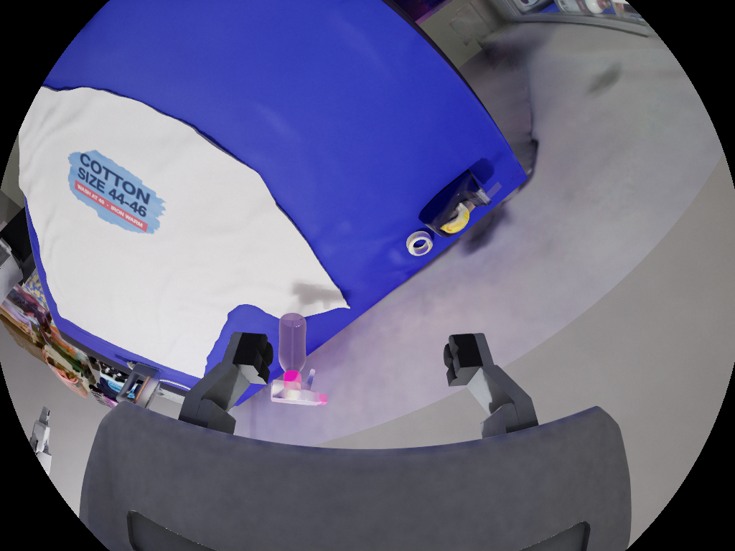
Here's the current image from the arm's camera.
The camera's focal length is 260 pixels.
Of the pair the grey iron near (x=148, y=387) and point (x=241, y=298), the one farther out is the grey iron near (x=148, y=387).
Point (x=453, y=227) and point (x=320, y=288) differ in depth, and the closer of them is point (x=453, y=227).
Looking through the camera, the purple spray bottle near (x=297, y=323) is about 47.1 cm away.
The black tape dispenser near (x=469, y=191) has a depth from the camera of 31.4 cm.
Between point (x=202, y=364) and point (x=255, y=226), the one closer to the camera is point (x=255, y=226).
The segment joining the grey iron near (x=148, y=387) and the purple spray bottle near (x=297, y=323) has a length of 61.6 cm.
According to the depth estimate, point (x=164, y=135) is 22.5 cm from the camera.
